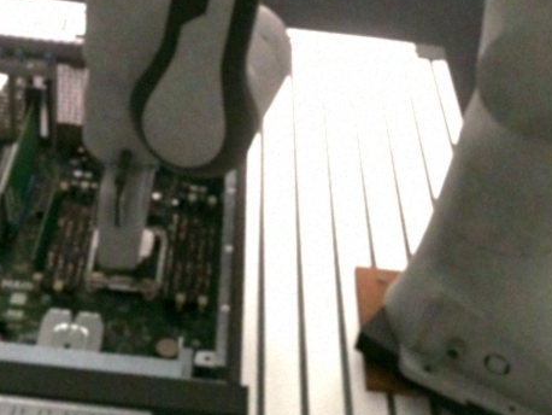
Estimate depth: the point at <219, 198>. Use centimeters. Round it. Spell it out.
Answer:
one hundred five centimetres
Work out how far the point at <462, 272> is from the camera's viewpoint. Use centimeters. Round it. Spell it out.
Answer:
eighty-four centimetres
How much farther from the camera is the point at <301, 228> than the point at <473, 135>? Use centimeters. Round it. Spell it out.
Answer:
twenty-seven centimetres
